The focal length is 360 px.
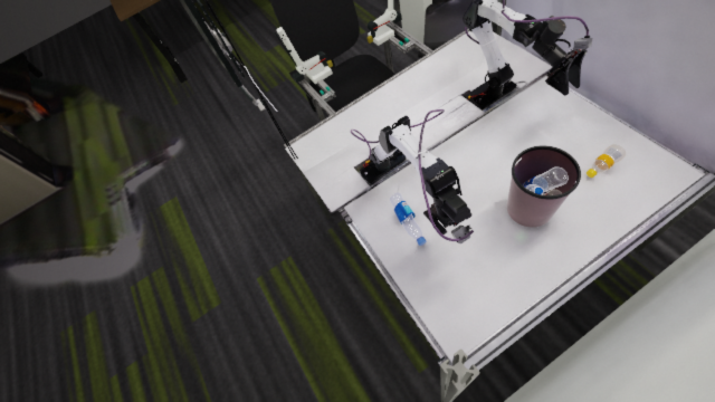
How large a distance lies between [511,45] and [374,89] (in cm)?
69.7

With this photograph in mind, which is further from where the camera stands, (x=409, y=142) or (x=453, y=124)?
(x=453, y=124)

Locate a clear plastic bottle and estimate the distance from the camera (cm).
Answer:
(408, 222), 137.5 cm

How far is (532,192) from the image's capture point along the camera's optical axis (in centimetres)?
111.7

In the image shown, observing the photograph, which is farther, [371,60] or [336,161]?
[371,60]

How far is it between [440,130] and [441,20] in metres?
1.400

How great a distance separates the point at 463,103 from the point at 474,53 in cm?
33.7

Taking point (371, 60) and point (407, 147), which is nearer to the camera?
point (407, 147)

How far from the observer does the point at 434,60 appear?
1832mm

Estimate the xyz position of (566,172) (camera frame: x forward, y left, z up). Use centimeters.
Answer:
(119.9, -69.0, 9.4)

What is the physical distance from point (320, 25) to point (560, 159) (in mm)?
1574

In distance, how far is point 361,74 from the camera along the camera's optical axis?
91.17 inches

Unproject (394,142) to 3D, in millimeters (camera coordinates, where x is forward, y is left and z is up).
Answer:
(1110, -114, 179)

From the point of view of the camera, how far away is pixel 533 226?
130.6 centimetres

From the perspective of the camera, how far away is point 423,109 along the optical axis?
66.34 inches

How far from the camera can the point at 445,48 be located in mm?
1861

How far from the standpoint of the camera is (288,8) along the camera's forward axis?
6.546 feet

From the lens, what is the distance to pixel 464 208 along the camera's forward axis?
3.254ft
